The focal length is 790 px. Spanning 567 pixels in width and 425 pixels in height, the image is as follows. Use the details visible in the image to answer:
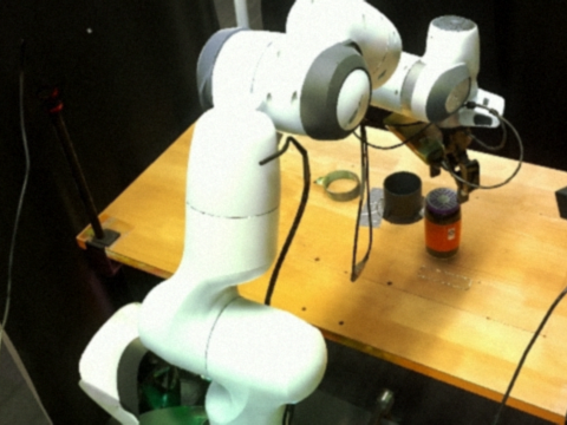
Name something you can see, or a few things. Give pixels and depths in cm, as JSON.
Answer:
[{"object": "black holder", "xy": [399, 191], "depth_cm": 169.4}, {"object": "dark ring", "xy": [343, 175], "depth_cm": 176.1}]

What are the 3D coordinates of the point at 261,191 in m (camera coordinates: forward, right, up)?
(0.872, -0.024, 0.023)

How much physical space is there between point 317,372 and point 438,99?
49.0 cm

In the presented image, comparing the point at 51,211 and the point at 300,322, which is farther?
the point at 51,211

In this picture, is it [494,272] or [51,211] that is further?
[51,211]

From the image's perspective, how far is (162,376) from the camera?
1.440m

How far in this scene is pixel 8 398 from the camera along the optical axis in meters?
2.513

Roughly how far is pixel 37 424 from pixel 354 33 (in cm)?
190.8

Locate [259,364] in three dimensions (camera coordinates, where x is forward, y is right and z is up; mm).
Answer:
(922, -28, -177)

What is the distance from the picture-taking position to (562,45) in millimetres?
1805

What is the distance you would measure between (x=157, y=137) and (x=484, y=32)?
81.8 centimetres

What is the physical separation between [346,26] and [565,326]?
0.754m

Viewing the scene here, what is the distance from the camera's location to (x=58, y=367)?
1.779 meters

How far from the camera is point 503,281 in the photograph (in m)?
1.488

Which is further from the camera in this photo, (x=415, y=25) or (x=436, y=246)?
(x=415, y=25)

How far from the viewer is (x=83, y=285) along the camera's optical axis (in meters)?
1.819

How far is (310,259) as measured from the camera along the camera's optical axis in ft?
5.235

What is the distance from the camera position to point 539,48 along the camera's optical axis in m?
1.852
